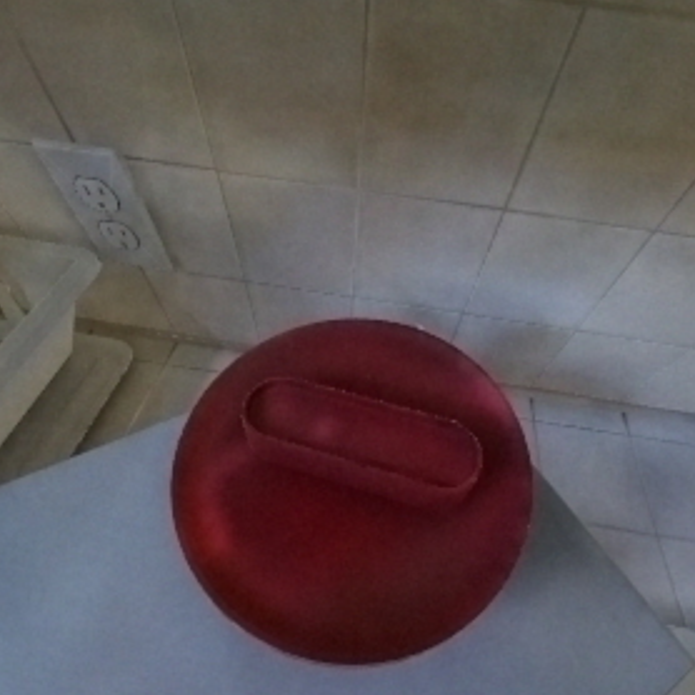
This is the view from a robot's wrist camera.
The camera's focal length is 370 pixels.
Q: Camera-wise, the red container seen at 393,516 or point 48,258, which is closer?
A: red container seen at 393,516
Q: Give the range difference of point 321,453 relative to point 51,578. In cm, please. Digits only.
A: -3.8
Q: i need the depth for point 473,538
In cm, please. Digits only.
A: 10.6
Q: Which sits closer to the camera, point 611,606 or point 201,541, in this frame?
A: point 201,541
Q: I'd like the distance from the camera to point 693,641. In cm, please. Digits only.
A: 26.8
